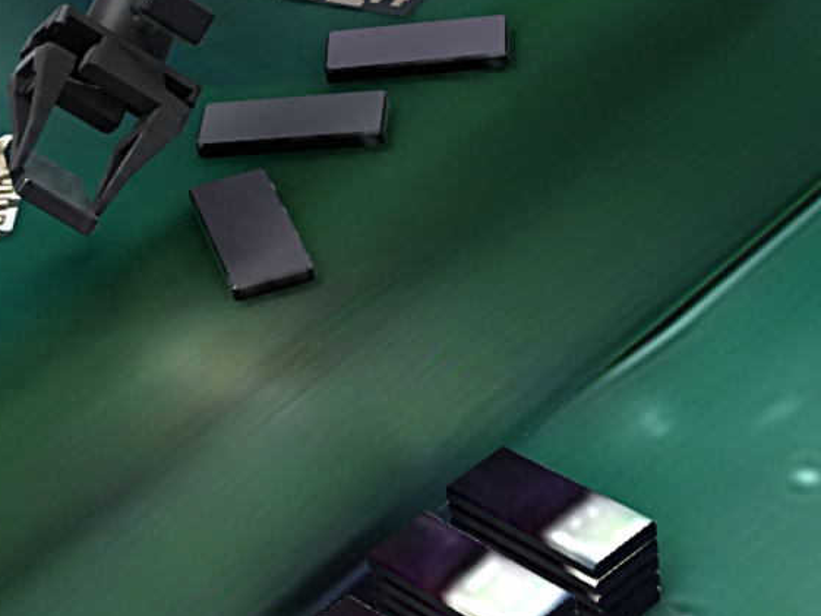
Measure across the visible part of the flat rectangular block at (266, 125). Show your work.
True size ≈ 12.6 cm
Opposite edges: (199, 131), (387, 117)
Size in pixels = √((387 - 199)² + (131 - 117)²) = 189 px
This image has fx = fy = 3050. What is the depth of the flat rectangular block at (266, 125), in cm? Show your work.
Depth = focal length · true size / size in pixels = 3050 · 12.6 / 189 = 203.3 cm
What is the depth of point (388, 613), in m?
1.61
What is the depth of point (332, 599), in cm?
165.1
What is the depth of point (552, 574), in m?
1.60
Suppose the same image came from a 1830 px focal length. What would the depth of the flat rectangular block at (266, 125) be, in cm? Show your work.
Depth = focal length · true size / size in pixels = 1830 · 12.6 / 189 = 122.0 cm
